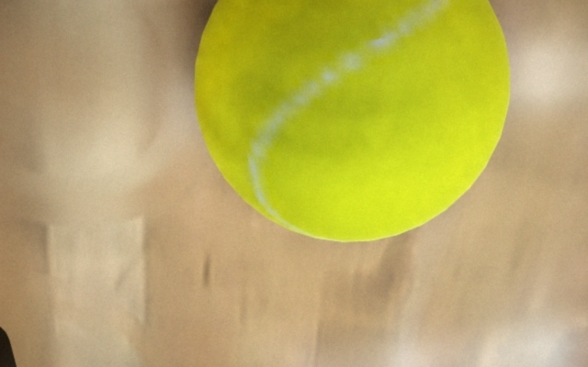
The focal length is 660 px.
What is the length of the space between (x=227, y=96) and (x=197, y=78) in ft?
0.046

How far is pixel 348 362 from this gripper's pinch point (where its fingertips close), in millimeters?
131

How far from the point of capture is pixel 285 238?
188 mm

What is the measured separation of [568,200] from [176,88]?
0.364 ft

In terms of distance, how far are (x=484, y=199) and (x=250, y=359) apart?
0.087 m

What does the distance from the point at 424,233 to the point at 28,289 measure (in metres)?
0.117

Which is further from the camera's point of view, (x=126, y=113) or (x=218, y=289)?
(x=218, y=289)

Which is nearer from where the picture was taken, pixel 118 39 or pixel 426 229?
pixel 118 39

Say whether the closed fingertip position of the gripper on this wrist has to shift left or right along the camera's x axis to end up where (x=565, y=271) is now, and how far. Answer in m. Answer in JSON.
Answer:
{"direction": "right", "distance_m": 0.069}

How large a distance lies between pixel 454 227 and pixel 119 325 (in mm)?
104

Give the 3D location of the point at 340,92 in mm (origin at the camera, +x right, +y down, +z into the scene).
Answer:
(7, -15, 107)

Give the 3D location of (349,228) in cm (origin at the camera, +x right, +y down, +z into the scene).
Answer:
(1.0, 0.9, 12.3)

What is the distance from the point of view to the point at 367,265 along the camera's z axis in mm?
192

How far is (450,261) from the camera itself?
0.192 metres

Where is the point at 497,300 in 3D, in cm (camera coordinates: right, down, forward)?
(6.1, 3.5, 19.8)

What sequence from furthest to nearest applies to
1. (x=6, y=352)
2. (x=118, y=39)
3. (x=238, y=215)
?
(x=238, y=215), (x=118, y=39), (x=6, y=352)

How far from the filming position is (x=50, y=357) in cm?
20.6

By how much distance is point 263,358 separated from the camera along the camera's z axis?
20.7 cm

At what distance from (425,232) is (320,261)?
3.1 centimetres

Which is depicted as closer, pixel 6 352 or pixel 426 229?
pixel 6 352

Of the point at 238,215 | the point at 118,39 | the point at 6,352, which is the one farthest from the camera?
the point at 238,215

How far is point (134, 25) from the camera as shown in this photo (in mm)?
160

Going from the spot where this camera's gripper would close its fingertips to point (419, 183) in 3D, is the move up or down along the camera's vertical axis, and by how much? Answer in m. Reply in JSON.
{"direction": "up", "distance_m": 0.018}

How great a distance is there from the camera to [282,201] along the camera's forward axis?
4.75 inches

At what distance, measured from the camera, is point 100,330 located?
20.1cm

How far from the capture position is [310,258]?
191 millimetres

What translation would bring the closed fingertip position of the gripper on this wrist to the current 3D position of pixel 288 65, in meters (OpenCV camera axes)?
(-0.011, -0.037, 0.025)
